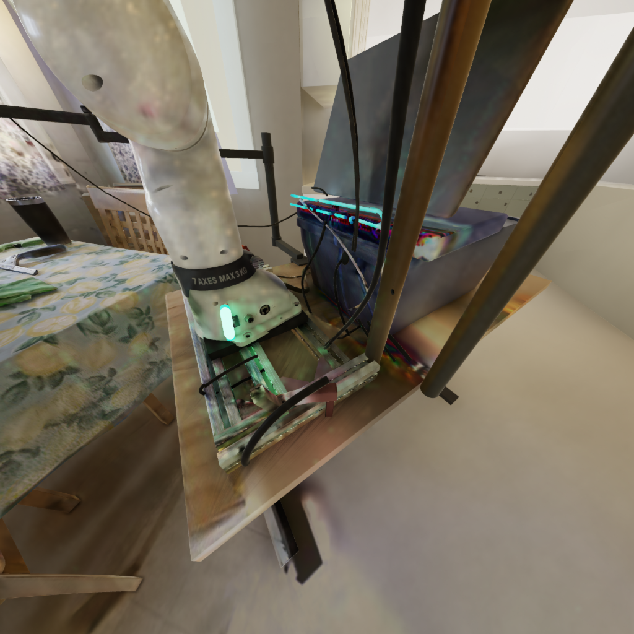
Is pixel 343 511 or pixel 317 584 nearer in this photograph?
pixel 317 584

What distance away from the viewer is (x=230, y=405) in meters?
0.290

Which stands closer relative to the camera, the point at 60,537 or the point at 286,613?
the point at 286,613

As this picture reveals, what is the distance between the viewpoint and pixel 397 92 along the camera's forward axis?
6.4 cm

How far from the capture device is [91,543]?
0.694 meters

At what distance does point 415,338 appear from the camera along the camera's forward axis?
456 millimetres

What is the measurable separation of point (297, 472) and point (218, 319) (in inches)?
10.30

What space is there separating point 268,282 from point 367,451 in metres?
0.948

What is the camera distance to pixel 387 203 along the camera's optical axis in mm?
103

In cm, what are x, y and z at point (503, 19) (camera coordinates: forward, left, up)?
(23.0, -21.8, 34.8)

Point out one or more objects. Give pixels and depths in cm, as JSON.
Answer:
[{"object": "squeegee", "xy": [12, 261], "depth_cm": 65.5}, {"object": "black tumbler", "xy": [53, 228], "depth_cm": 78.1}]

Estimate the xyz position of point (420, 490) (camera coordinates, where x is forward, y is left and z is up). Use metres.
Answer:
(0.823, -0.430, -0.722)

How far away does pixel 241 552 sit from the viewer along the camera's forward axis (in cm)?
68.5

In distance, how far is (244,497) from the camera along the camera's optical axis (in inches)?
9.42

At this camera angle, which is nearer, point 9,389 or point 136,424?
point 9,389

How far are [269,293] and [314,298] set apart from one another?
221mm

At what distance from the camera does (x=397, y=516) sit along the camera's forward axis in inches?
29.93

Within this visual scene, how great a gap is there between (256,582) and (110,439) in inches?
35.41
